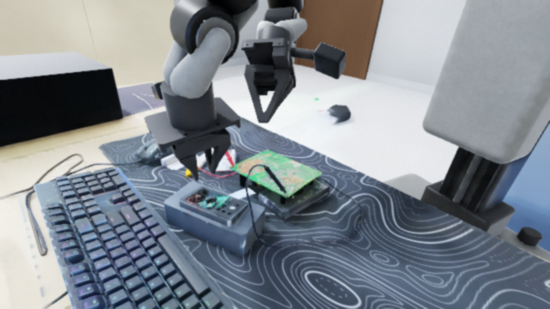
depth of the computer case at pixel (74,100)
Give it in inches. Answer in a sentence.
Answer: It's roughly 27.3 inches from the lens.
Determine the distance from the computer case at pixel (74,100) to the grey enclosure at pixel (217,230). Give it in inches. Tell me briefly.
Answer: About 23.2 inches, straight-line.
The grey enclosure at pixel (217,230) vs point (328,166), which is nearer the lens? Tell me briefly.
Answer: The grey enclosure at pixel (217,230), I think.
